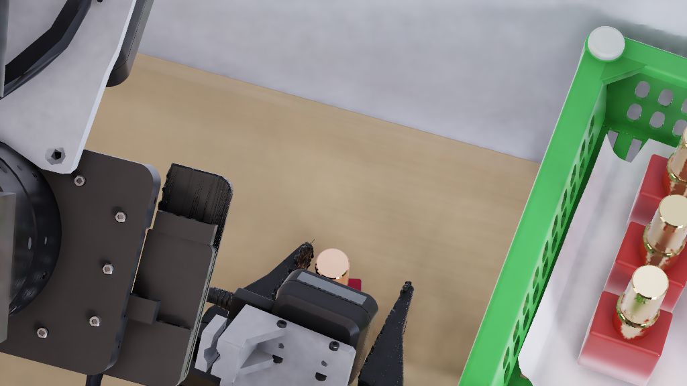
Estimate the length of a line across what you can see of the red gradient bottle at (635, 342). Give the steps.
Real span ≈ 3.2 cm
Edges: (588, 326), (662, 351)
Apparent span = √((662 - 588)² + (351 - 326)²) = 78 px
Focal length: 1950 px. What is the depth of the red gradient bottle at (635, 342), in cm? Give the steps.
Depth = focal length × real span / apparent span = 1950 × 3.2 / 78 = 80.0 cm
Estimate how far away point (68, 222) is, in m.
0.58
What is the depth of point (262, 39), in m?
1.00
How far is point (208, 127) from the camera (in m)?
1.03
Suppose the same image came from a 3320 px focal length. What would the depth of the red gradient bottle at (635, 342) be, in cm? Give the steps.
Depth = focal length × real span / apparent span = 3320 × 3.2 / 78 = 136.2 cm
